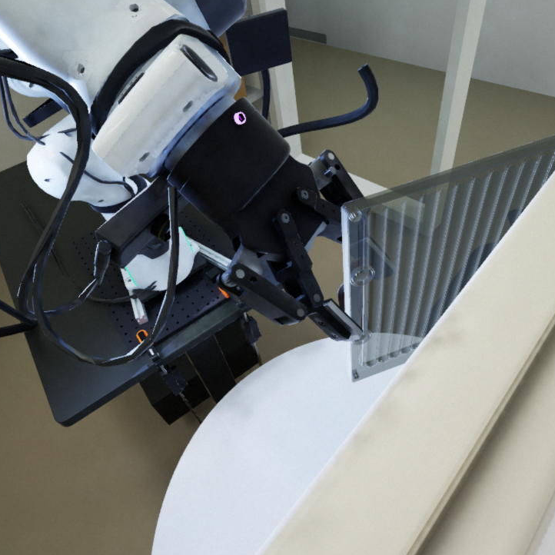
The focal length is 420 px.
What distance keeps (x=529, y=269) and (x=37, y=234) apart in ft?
4.34

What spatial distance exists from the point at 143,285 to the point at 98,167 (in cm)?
32.1

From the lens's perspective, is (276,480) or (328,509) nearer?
(328,509)

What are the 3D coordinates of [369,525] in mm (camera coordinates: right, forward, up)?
(22, 100, -59)

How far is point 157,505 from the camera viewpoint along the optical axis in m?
1.57

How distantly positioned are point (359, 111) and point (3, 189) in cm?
117.5

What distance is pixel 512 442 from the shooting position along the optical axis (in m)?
0.12

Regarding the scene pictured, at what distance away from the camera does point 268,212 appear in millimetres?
280

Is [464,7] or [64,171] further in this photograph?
[464,7]

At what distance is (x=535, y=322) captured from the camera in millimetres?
129

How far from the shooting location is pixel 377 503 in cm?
10.3

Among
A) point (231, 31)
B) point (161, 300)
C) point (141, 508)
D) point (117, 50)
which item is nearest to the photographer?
point (117, 50)

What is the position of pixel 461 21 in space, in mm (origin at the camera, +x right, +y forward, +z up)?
(641, 1470, 889)

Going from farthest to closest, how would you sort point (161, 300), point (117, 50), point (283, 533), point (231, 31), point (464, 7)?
point (464, 7) > point (161, 300) > point (231, 31) > point (117, 50) > point (283, 533)

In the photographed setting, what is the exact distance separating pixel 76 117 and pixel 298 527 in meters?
0.23

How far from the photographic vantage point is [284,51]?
0.87m

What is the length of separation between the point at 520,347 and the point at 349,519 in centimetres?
7.0

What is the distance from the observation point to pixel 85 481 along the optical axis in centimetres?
166.6

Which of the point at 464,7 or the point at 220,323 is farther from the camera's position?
the point at 464,7

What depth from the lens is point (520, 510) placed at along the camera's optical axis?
10.8cm

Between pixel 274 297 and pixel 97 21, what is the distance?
179 millimetres

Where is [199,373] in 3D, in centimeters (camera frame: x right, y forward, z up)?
(-20.6, 111.9, -25.5)

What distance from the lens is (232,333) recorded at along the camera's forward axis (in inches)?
65.12
